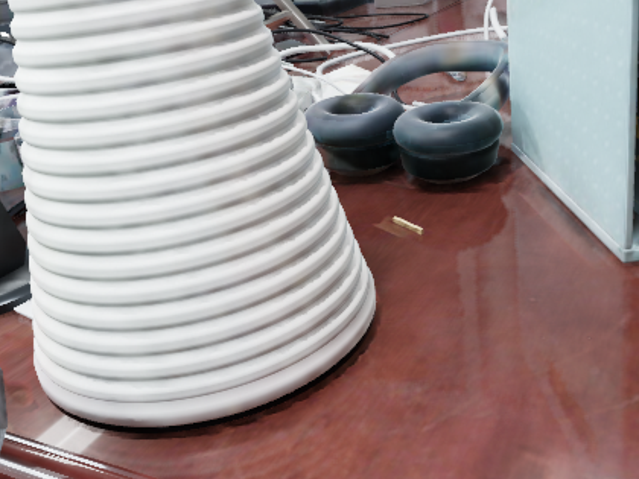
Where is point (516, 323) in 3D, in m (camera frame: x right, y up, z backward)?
(0.092, -0.039, -0.321)

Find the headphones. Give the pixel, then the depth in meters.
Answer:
(353, 128), 0.501 meters

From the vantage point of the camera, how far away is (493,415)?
0.266 m

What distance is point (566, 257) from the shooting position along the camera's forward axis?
0.371m

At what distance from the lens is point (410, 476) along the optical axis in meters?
0.243

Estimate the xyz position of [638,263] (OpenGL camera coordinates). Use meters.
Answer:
(0.164, -0.012, -0.354)

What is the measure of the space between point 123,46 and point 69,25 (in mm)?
22

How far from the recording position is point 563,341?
0.993 ft

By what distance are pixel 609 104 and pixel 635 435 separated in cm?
17.1

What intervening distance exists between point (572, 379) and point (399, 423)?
0.073m

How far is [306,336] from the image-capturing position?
292 millimetres

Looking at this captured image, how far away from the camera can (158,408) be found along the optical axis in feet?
0.911

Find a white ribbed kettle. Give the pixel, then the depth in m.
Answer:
(189, 297), 0.271 m

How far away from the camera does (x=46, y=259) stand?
0.286m

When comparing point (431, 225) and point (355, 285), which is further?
point (431, 225)

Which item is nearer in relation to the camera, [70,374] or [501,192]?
[70,374]

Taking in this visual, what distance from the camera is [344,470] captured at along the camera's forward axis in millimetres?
251

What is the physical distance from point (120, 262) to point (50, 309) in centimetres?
4.6

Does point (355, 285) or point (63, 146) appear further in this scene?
point (355, 285)

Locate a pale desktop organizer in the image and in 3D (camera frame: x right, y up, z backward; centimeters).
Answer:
[595,134], at (14.8, 5.6, -36.6)
